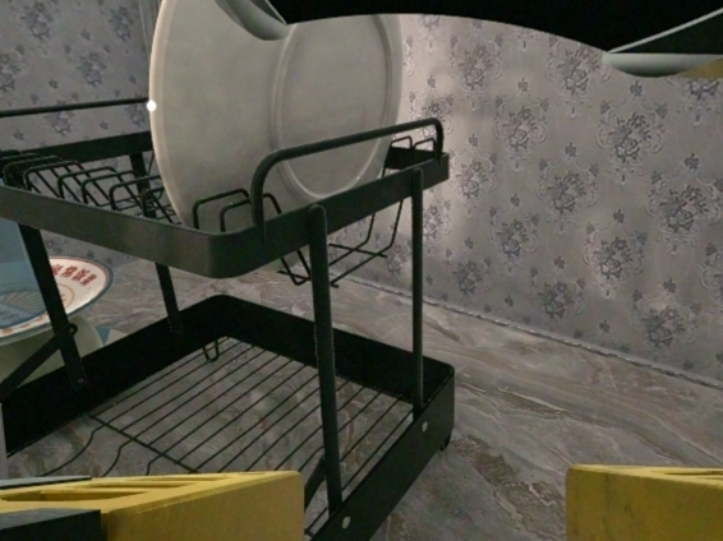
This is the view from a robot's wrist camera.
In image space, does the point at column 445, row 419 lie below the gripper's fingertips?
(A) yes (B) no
B
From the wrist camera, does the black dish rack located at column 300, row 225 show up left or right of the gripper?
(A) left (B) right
A
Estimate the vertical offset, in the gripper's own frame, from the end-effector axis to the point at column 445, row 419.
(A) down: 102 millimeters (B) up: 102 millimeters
A
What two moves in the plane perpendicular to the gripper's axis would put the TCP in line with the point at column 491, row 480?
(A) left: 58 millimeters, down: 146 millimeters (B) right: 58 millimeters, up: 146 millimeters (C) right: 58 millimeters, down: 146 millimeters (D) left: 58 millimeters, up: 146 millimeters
C
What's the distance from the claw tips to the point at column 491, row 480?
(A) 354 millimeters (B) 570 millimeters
A
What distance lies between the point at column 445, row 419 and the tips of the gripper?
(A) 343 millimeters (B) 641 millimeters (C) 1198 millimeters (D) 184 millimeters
A
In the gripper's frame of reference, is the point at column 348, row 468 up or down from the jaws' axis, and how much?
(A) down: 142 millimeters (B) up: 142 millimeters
A
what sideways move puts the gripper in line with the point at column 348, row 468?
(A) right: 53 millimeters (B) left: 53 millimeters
B
